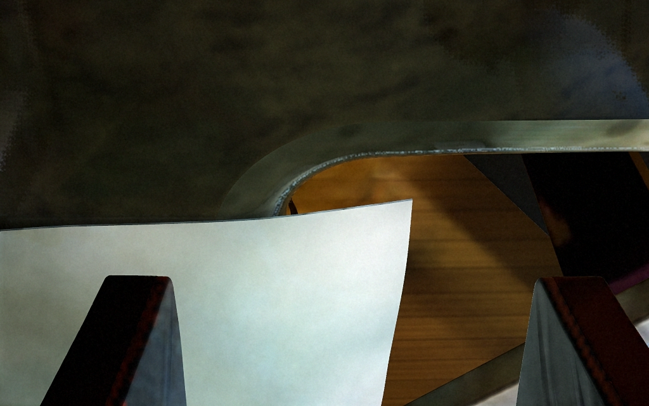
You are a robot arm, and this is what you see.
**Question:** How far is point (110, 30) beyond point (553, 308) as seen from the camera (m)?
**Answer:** 0.097 metres

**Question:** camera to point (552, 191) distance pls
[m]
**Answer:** 0.565 metres

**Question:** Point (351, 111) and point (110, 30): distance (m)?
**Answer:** 0.061 metres

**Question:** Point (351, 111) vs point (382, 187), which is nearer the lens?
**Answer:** point (351, 111)

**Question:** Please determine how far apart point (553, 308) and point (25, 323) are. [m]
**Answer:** 0.203 metres

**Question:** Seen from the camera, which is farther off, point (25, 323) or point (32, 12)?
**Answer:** point (25, 323)

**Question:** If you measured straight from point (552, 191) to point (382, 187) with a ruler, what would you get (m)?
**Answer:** 0.859 metres

